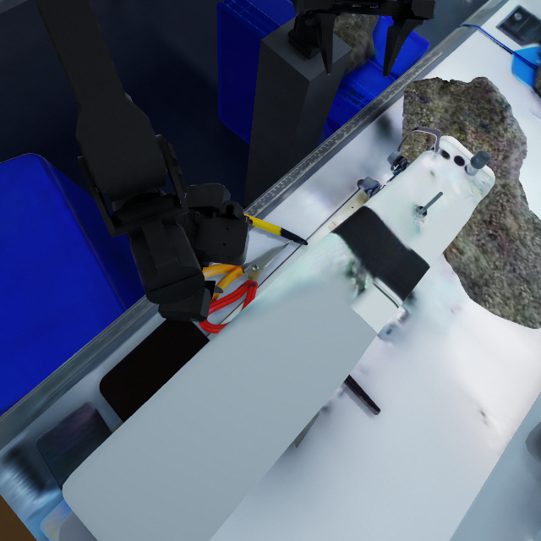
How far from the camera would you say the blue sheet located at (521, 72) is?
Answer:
833 millimeters
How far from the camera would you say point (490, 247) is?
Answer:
678 millimeters
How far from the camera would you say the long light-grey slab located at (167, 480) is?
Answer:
308 millimeters
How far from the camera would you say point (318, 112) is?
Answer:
920 millimeters
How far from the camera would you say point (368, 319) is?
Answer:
374 millimeters
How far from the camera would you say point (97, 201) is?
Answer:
332 millimeters
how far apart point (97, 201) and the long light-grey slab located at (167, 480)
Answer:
245 millimeters
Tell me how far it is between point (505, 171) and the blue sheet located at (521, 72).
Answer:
281 millimeters
